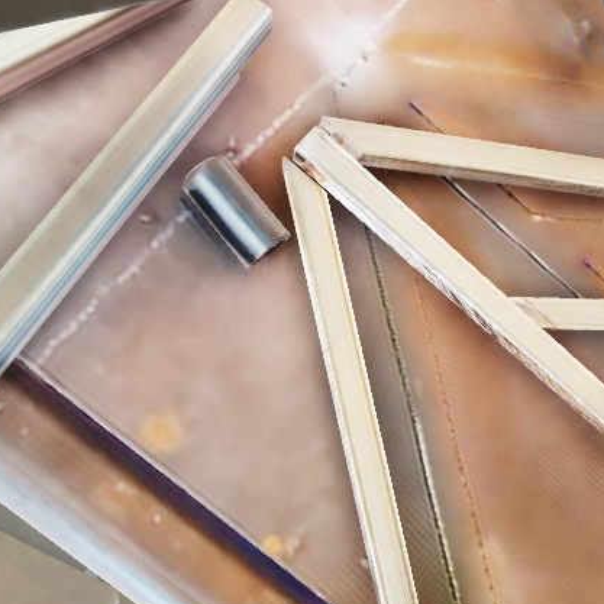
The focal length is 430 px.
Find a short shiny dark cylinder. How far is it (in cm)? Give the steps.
Location: (207, 189)
Endpoints: (198, 164), (270, 254)
Apparent span = √((270 - 198)² + (254 - 164)²) = 115 px
Actual span ≈ 3.8 cm
Depth = focal length · actual span / apparent span = 430 · 3.8 / 115 = 14.2 cm
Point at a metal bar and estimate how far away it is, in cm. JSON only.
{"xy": [204, 76], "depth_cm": 13.2}
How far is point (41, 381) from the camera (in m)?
0.147
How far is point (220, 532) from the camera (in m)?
0.152
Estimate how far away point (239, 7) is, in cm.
13.6
